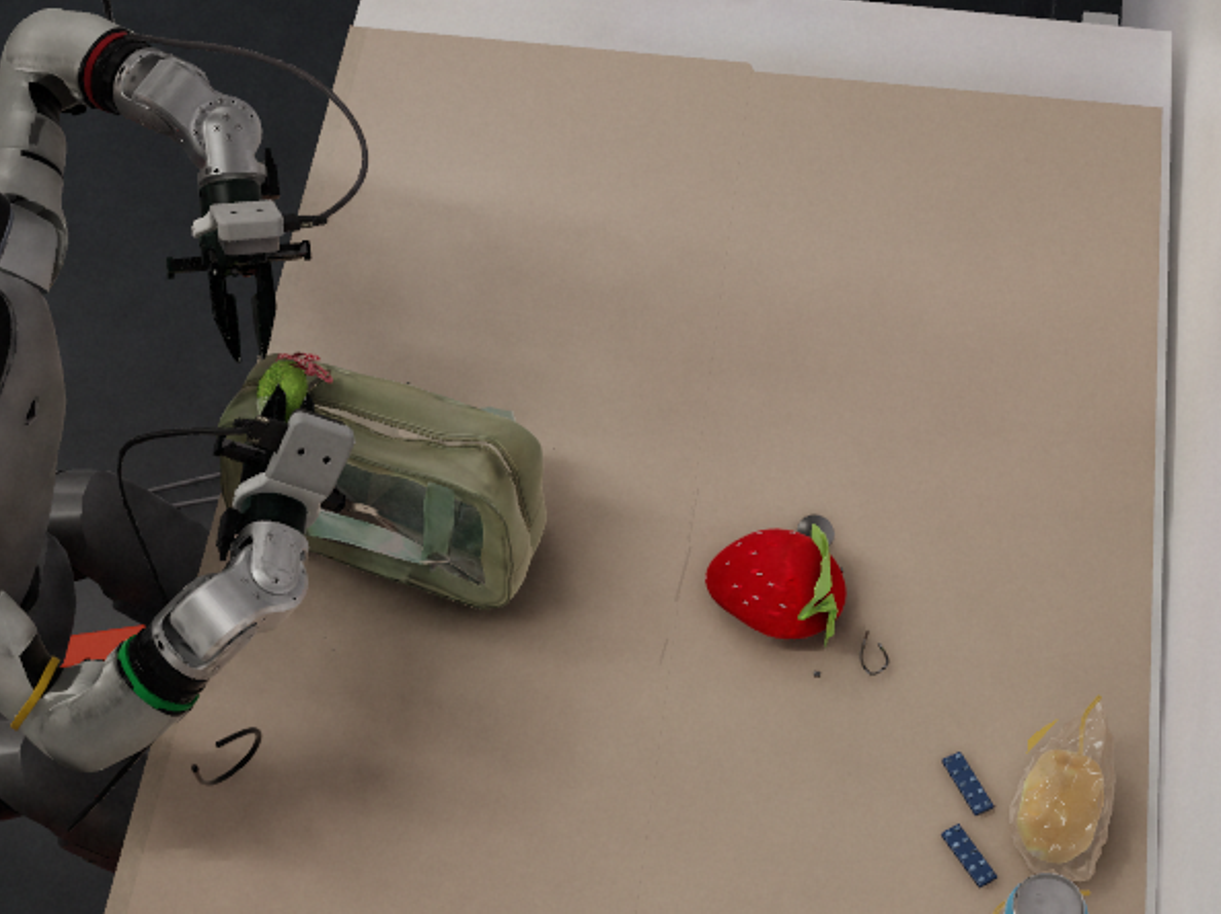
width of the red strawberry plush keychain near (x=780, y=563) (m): 0.1
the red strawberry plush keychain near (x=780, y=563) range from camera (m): 2.2
